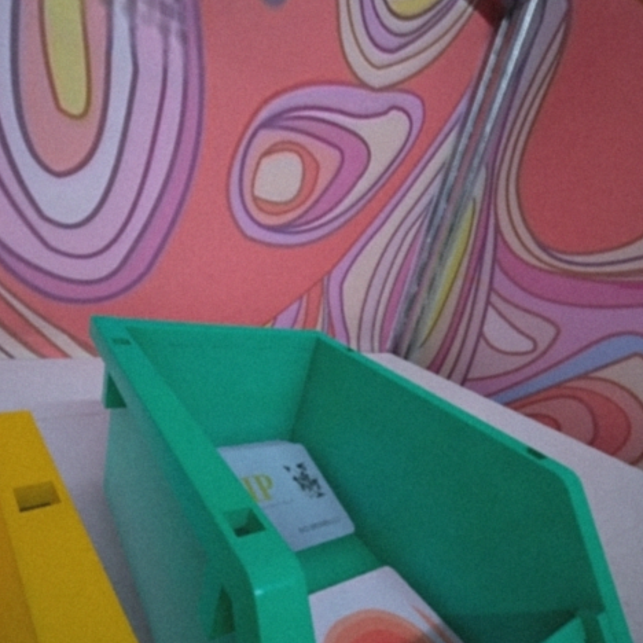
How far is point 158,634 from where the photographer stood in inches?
4.49

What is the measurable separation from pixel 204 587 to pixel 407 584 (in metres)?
0.118

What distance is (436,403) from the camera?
168mm

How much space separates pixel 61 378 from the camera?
267 millimetres

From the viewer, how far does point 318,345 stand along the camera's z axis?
0.224m

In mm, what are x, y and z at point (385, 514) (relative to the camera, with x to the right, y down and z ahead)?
(27, 85, 180)

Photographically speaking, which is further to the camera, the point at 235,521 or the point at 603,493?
the point at 603,493

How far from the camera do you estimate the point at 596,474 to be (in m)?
0.353

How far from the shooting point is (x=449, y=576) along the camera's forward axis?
0.154 metres

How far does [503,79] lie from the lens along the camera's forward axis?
57.8cm

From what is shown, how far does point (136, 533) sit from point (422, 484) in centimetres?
11.0

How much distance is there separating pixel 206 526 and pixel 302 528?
0.112 m

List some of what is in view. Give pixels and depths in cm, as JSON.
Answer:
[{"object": "white card", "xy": [427, 616], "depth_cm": 15.0}]

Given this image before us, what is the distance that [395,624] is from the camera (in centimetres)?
14.1

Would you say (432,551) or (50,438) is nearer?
(432,551)

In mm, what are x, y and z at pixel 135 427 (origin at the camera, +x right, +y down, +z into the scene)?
(-66, 38, 139)

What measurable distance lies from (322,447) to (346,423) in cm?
2.3

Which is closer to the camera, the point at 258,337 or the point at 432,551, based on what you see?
the point at 432,551
